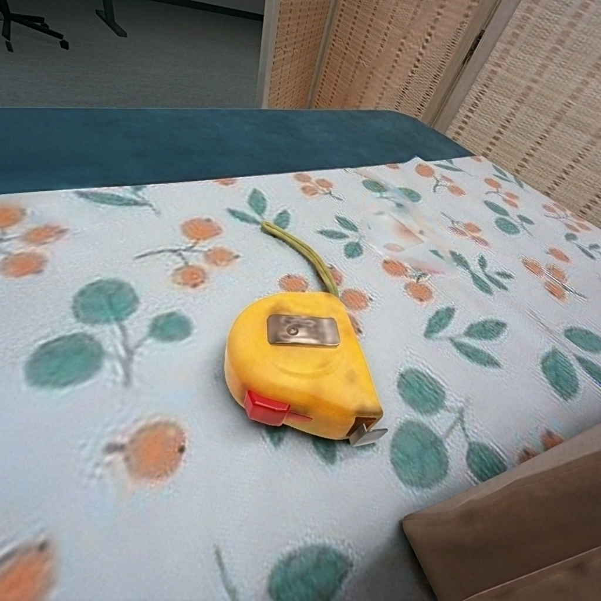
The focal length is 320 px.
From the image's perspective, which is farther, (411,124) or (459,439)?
(411,124)

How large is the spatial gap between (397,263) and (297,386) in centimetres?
17.6

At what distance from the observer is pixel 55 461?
129mm

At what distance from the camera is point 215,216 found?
0.259 m

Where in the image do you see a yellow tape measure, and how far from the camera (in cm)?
(278,358), 14.5 cm

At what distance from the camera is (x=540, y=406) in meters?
0.209

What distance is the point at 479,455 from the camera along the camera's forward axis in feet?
0.579

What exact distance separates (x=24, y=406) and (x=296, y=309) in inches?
4.98

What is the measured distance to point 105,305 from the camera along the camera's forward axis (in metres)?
0.182

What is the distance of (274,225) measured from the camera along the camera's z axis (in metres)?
0.261

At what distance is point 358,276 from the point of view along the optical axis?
0.836 feet

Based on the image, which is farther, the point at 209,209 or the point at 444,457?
the point at 209,209

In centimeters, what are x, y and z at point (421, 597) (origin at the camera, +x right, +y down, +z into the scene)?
(4.8, 11.8, 12.8)

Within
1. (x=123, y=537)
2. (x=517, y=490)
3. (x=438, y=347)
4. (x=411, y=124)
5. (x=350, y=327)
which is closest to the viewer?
(x=517, y=490)

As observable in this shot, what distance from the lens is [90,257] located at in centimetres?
20.1

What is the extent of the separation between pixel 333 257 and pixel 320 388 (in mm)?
143

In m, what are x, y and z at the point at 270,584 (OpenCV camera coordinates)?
(-0.011, 0.105, 0.120)

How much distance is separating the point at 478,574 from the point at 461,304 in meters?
0.191
